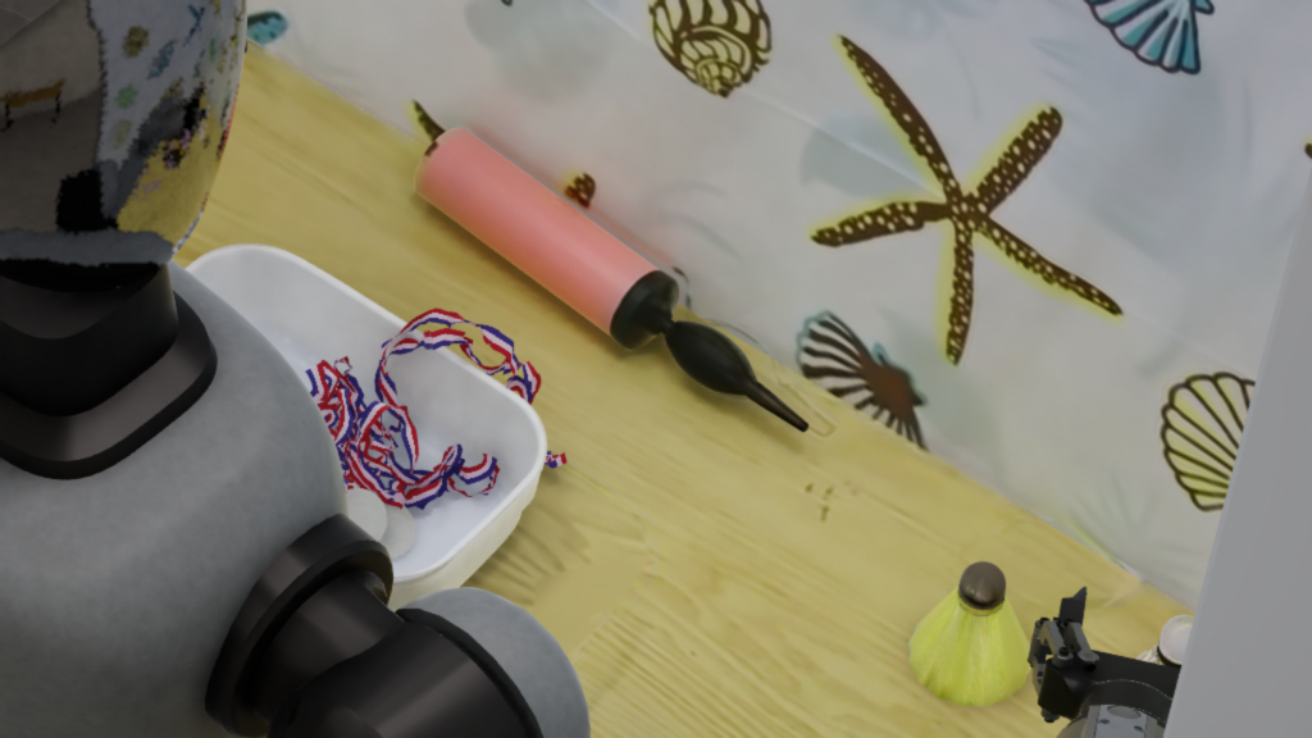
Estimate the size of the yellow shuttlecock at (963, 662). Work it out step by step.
Real span ≈ 6.9 cm
Endpoints: (935, 695), (1011, 607)
Span in pixels = √((1011 - 935)² + (695 - 607)²) = 116 px
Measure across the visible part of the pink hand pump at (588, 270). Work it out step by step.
Real span ≈ 29.4 cm
Endpoints: (424, 152), (808, 427)
Span in pixels = √((808 - 424)² + (427 - 152)²) = 472 px
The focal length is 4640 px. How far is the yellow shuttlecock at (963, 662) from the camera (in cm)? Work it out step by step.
Depth = focal length × real span / span in pixels = 4640 × 6.9 / 116 = 276.0 cm
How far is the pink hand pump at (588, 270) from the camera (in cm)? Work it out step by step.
Depth = focal length × real span / span in pixels = 4640 × 29.4 / 472 = 289.0 cm
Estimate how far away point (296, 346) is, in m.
2.740
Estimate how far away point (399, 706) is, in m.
1.903
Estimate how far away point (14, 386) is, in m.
1.919
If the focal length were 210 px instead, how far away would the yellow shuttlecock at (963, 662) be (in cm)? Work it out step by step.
Depth = focal length × real span / span in pixels = 210 × 6.9 / 116 = 12.5 cm
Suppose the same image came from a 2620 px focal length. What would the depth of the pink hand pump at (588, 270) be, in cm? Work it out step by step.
Depth = focal length × real span / span in pixels = 2620 × 29.4 / 472 = 163.2 cm
